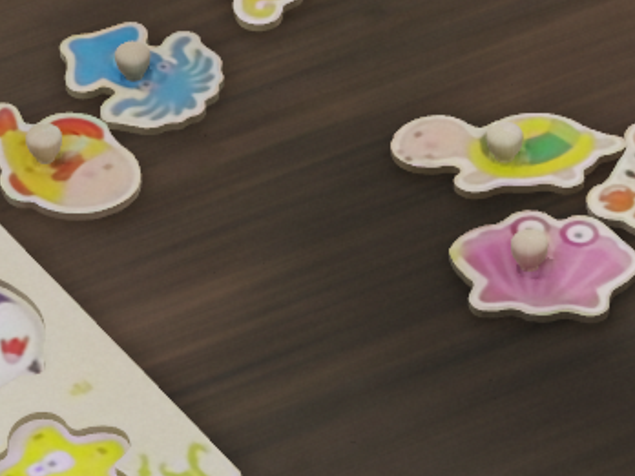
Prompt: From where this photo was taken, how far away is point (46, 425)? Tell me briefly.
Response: Around 1.47 m.

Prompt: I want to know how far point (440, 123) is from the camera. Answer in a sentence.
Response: It's roughly 1.58 m from the lens.

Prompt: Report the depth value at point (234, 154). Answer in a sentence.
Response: The depth is 1.58 m.

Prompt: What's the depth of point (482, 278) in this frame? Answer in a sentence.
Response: It's about 1.52 m away.

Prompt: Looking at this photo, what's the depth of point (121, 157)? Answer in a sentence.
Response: That's 1.57 m.

